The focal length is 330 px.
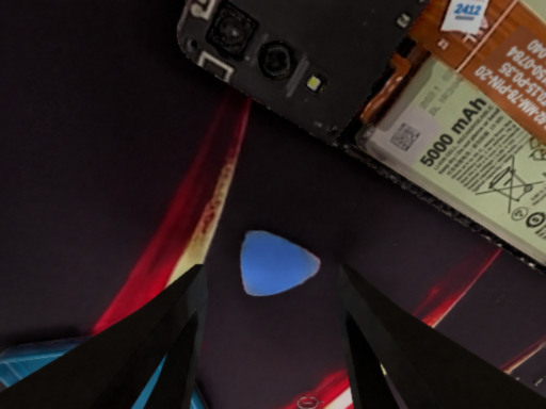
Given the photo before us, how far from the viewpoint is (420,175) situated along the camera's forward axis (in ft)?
0.31

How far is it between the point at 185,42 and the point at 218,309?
3.87 inches

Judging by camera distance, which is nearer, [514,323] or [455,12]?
[455,12]

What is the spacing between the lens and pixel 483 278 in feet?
0.41

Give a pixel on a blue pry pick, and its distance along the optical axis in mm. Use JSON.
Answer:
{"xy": [284, 258], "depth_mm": 119}

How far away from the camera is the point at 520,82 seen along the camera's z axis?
8.2 centimetres

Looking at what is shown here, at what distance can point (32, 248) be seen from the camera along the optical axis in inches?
4.75

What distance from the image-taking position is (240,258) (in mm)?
119

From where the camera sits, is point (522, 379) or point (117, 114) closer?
point (117, 114)

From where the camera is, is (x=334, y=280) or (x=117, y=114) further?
(x=334, y=280)

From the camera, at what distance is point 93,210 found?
11.3 cm

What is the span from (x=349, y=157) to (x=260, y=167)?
0.090 feet

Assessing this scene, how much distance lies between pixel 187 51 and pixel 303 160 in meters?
0.04

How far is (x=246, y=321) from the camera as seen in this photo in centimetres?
13.8

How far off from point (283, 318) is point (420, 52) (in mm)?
106

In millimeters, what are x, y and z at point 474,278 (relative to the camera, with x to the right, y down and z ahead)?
(75, 28, 126)

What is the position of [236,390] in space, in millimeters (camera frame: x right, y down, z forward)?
(-18, 90, 162)

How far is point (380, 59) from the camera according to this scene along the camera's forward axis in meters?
0.08
